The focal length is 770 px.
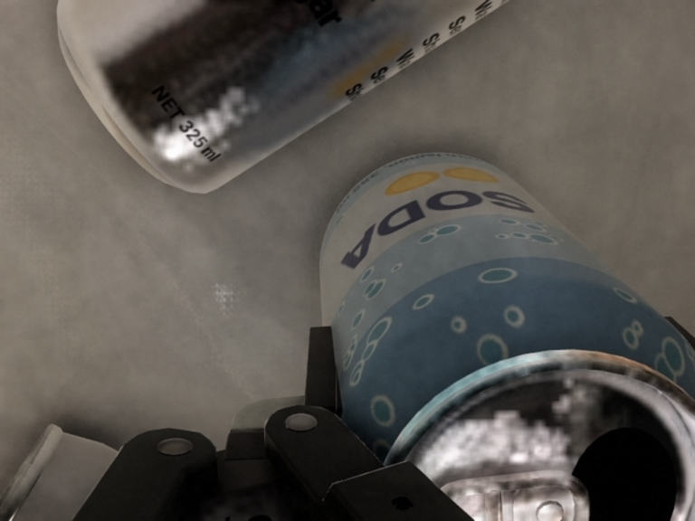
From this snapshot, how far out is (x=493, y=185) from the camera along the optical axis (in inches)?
7.05

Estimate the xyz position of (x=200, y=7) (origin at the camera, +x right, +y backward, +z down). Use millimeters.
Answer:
(-30, -155, -51)

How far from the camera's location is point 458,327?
0.379 ft

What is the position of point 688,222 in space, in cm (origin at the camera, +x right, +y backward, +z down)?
(10.5, -23.9, -1.2)

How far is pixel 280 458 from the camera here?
108mm

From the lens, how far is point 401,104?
8.73 inches

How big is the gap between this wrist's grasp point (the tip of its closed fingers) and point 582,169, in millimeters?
90

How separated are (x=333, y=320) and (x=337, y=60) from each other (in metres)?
0.06

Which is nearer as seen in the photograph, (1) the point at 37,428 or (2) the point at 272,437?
(2) the point at 272,437

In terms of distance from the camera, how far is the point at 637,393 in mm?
114

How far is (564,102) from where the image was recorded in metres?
0.23

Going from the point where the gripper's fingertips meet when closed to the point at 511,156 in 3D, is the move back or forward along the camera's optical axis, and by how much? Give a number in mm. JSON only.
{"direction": "forward", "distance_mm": 61}

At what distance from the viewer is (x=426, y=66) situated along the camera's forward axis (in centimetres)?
21.9

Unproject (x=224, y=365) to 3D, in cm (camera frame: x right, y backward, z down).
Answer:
(-3.9, -24.7, 3.4)

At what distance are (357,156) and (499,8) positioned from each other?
0.186 ft

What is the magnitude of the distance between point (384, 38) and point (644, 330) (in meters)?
0.08

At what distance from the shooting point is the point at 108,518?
0.09 metres

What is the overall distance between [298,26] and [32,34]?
0.09 m

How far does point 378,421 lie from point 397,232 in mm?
52

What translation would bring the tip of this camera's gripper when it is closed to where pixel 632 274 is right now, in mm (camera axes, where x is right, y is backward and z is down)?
(62, -76, -17)

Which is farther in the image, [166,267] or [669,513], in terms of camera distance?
[166,267]

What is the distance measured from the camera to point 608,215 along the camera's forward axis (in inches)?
9.35

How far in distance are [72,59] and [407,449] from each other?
0.357ft

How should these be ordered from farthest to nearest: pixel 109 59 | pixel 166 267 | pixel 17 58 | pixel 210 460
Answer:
1. pixel 166 267
2. pixel 17 58
3. pixel 109 59
4. pixel 210 460

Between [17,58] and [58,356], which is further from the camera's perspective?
[58,356]

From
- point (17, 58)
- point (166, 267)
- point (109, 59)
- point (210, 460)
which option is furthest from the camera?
point (166, 267)

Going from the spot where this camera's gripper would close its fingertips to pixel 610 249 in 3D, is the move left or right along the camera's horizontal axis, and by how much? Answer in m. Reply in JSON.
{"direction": "right", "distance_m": 0.054}
